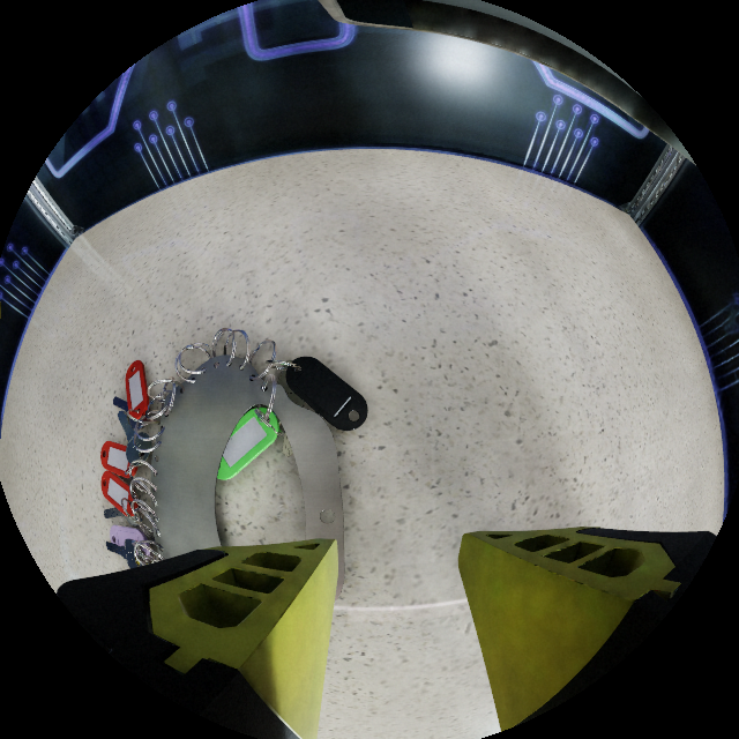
* **depth to the metal key plate located at (215, 411):** 12.9 cm
* **the point at (469, 487) camera distance:** 12.2 cm
* **the point at (305, 94) compared to the point at (597, 420), nearer:** the point at (597, 420)
